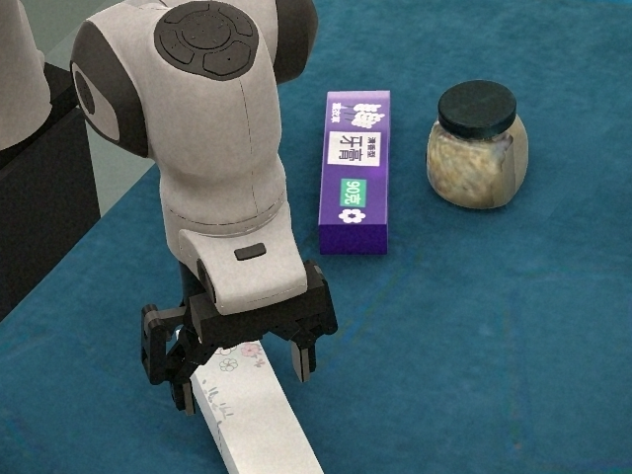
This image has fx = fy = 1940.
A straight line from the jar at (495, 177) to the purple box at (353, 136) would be 0.14 m long.
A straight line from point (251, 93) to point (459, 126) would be 0.43 m long.
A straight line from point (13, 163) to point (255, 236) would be 0.53 m long.
